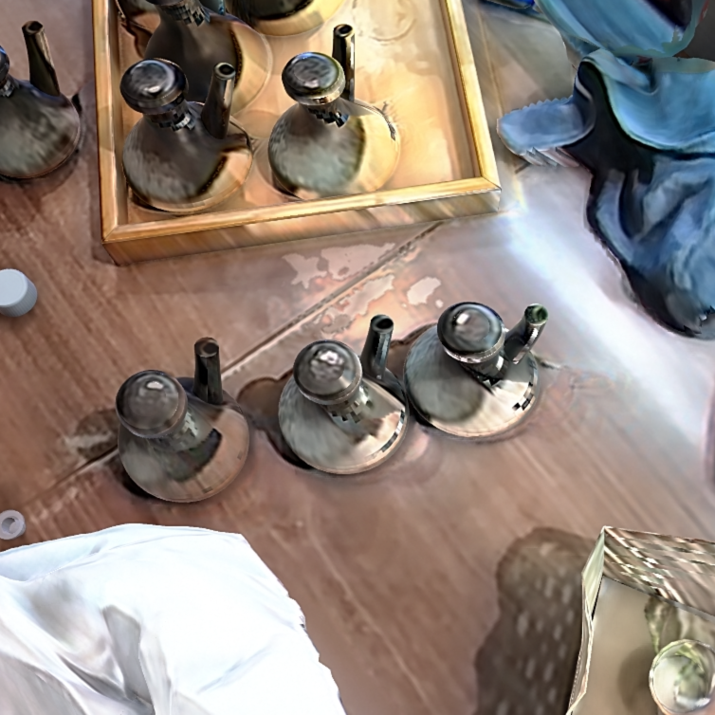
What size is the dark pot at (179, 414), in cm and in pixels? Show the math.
Real size ≈ 7.2 cm
Edges: (118, 449), (238, 405)
Size in pixels = √((238 - 118)² + (449 - 405)²) = 128 px
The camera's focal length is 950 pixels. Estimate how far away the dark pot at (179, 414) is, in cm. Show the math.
Depth = focal length · real size / size in pixels = 950 · 7.2 / 128 = 53.4 cm
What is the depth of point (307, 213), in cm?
58.8
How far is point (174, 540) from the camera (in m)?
0.429
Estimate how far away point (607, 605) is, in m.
0.534
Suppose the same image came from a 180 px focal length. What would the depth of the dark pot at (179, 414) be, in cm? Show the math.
Depth = focal length · real size / size in pixels = 180 · 7.2 / 128 = 10.1 cm
